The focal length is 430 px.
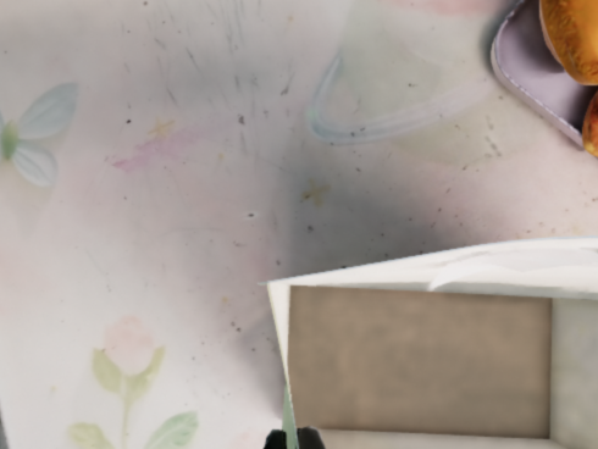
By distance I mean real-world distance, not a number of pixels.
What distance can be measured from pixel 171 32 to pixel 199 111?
6.9 centimetres

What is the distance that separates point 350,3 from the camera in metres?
0.363

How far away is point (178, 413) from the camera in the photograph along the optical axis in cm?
32.7

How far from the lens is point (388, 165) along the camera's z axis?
0.346 metres

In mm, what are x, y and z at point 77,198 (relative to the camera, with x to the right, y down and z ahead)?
(-176, -18, 349)

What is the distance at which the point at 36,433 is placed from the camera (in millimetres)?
328

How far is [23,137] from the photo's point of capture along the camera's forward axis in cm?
35.6

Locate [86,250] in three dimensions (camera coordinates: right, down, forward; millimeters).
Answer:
(-169, 24, 344)

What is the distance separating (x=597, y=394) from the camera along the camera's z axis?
0.882 ft

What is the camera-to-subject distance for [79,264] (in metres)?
0.343

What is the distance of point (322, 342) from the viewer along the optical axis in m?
0.324

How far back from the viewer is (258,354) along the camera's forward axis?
331mm

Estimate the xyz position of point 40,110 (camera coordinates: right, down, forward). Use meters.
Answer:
(-0.207, -0.088, 0.358)

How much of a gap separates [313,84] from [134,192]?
0.167 metres

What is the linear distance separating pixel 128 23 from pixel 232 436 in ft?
1.119
